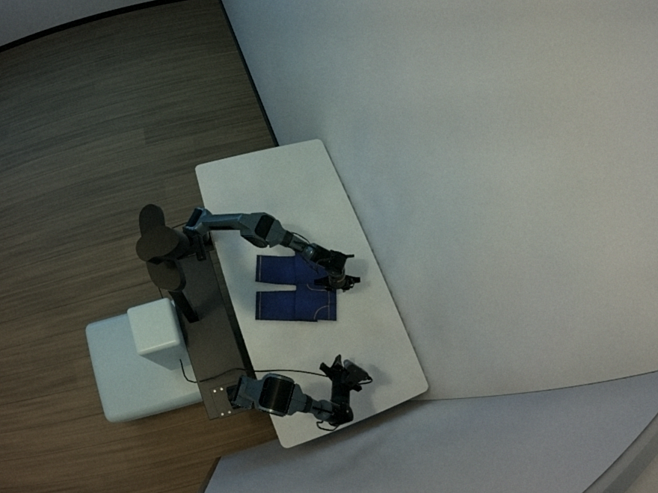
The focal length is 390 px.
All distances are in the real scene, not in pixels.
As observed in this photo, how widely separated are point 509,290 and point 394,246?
0.57m

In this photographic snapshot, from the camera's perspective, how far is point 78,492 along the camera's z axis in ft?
5.01

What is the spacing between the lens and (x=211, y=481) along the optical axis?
1207 millimetres

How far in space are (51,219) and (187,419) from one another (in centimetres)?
153.6

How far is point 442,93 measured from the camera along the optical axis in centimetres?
92.1

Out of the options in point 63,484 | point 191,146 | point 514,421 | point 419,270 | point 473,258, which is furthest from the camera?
point 191,146

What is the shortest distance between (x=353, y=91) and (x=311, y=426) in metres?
1.22

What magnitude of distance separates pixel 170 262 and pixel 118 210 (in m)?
1.76

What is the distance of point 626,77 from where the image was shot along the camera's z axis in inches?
18.14

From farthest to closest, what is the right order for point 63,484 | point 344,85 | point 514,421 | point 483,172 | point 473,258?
point 63,484
point 344,85
point 473,258
point 483,172
point 514,421

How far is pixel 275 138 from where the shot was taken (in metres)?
2.56

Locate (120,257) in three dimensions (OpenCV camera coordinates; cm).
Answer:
(-123.8, 7.0, 210.9)

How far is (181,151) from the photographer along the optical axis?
2.47m

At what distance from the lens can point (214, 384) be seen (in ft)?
4.12

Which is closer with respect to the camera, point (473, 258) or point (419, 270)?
point (473, 258)

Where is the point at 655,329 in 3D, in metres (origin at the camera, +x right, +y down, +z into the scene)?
(0.580, 0.150, 0.518)

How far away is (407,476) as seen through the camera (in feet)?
2.23

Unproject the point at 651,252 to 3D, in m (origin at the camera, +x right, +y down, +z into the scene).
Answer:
(0.545, 0.013, 0.506)

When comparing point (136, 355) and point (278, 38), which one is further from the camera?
point (278, 38)

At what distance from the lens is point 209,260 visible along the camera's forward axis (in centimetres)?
143.0

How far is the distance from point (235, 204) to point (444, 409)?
43.48 inches

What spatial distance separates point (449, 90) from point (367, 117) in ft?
1.55

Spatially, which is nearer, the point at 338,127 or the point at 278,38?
the point at 338,127
